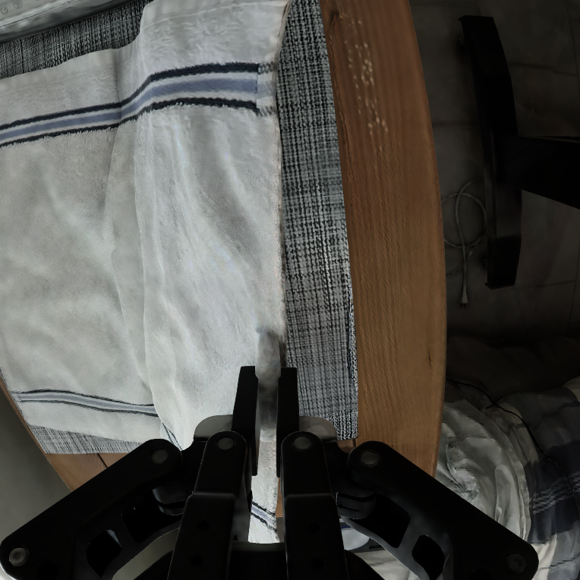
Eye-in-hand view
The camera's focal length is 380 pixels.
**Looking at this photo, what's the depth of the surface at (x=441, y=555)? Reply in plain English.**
It's 0.079 meters away.

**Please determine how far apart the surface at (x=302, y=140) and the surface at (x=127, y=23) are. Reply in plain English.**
My estimate is 0.142 meters.

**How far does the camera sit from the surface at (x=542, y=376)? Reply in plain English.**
The surface at (x=542, y=376) sits about 0.728 meters away.

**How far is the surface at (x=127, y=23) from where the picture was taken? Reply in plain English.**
I'd say 0.189 meters.

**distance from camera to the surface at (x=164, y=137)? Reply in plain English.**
It's 0.151 meters away.

